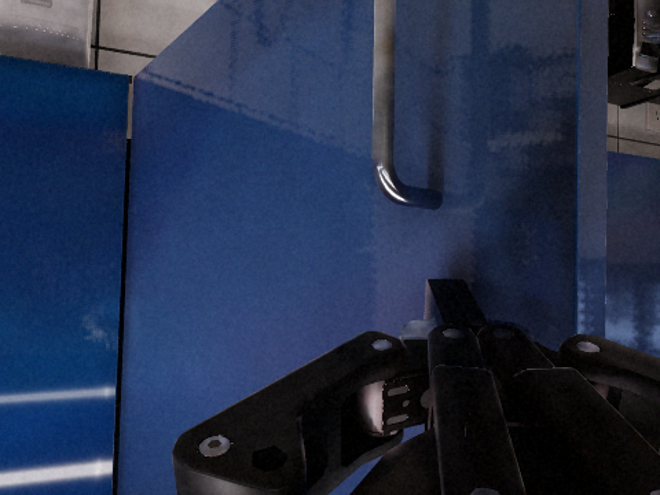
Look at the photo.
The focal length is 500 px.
I want to know how far pixel column 124, row 91 is from the camera.
(A) 48.0cm
(B) 286.1cm
(C) 87.0cm
(D) 157.8cm
Answer: A
depth of pixel column 263, row 315
(A) 14.6cm
(B) 27.5cm
Answer: B
Out of pixel column 35, row 101 and pixel column 222, row 117, which is closer in?
(A) pixel column 35, row 101
(B) pixel column 222, row 117
Answer: B
depth of pixel column 91, row 21
(A) 111.8cm
(B) 79.6cm
Answer: B
which of pixel column 388, row 398 and pixel column 261, row 245 does the camera see from farther away
(A) pixel column 388, row 398
(B) pixel column 261, row 245
Answer: B
Determine the distance from pixel column 261, row 245 to pixel column 35, row 101.
(A) 31.4cm
(B) 56.5cm
(C) 101.5cm
(D) 17.5cm
Answer: A
